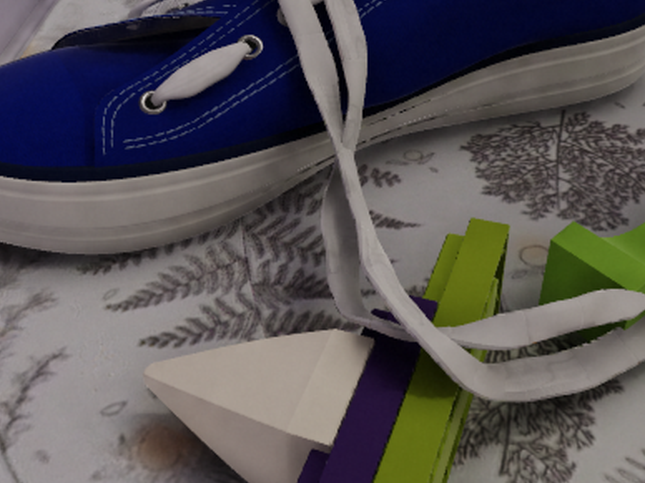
Q1. Find the depth of the point at (192, 256).
A1. 0.297 metres

Q2. Depth of the blue shoe seen at (102, 158) from the viewer?
A2. 0.280 metres

Q3. what depth is the white block seen at (315, 392) at
A3. 0.217 metres

Q4. Please tell me the depth of the point at (466, 5) as seen from the camera.
A4. 0.307 metres

Q5. what is the distance from camera to the point at (501, 296) minus the distance to the point at (216, 354)
A5. 0.049 metres

Q6. What's the distance to the point at (255, 138) from the camera position?
A6. 0.297 metres

